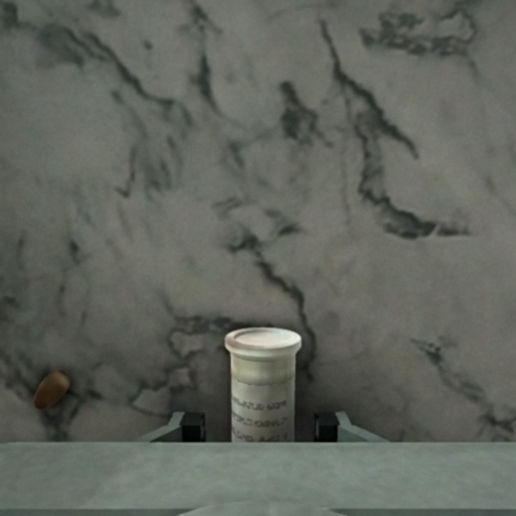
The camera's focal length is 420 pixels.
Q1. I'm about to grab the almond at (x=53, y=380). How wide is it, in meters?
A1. About 0.012 meters

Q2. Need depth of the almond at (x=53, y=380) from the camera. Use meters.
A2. About 0.199 meters

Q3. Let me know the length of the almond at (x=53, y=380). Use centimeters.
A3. About 2.2 centimeters

